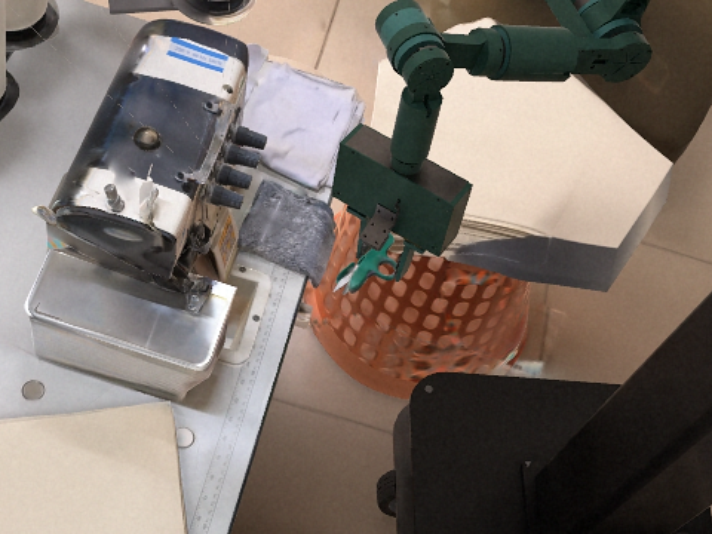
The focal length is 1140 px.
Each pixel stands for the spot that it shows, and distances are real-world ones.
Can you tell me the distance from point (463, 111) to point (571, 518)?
0.672 m

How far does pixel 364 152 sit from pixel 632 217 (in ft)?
2.300

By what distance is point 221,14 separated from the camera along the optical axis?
148.5 cm

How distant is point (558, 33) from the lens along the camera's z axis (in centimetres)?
124.4

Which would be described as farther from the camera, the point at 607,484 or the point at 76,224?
the point at 607,484

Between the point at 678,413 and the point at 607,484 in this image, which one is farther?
the point at 607,484

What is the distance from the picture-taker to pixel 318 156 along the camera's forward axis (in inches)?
61.05

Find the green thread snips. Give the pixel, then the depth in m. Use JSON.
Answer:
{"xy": [365, 266], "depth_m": 1.392}

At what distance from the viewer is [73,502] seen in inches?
48.32

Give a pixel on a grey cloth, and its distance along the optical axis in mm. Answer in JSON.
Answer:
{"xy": [295, 238], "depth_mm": 1475}

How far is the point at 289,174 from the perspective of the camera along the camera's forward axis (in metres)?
1.523

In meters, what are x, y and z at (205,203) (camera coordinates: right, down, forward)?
(-0.169, -0.071, 1.283)

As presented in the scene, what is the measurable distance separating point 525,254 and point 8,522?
3.008ft

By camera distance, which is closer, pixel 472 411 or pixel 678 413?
pixel 678 413

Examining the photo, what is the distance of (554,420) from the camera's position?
1.808m

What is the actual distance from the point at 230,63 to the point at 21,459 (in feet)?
1.644

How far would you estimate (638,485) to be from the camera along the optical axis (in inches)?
55.45

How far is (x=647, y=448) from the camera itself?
1.375 metres

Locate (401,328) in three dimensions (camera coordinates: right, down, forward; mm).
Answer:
(81, 111, 2058)
